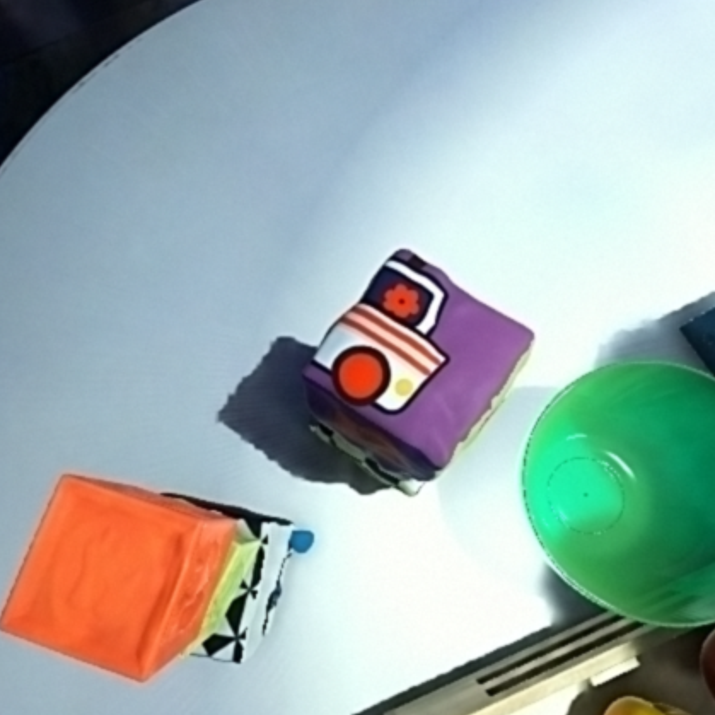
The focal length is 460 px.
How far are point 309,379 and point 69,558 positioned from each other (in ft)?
0.372

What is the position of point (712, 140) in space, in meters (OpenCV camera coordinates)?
(0.304, -0.180, 0.456)

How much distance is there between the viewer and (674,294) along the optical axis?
40.2 centimetres

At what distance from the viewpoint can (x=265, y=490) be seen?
1.087 feet

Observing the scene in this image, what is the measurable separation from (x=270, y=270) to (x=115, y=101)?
0.229 meters

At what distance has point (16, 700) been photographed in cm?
27.1

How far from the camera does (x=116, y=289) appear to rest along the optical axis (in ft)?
1.268

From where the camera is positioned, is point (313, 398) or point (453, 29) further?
point (453, 29)

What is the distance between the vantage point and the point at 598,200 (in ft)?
1.415

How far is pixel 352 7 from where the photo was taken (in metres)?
0.500

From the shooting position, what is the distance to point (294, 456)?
0.342 m

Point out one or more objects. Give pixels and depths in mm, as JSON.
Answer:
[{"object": "red-orange block", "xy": [110, 584], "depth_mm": 140}, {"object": "large picture block", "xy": [403, 340], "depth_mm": 203}, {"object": "green bowl", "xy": [654, 543], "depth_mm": 317}, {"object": "lime green block", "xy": [238, 548], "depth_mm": 193}]

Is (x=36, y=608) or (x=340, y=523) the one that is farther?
(x=340, y=523)

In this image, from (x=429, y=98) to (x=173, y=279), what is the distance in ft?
0.929

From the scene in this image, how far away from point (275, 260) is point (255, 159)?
10.1 centimetres

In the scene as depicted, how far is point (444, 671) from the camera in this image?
292 millimetres

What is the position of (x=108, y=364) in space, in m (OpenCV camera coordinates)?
(-0.204, 0.008, 0.363)
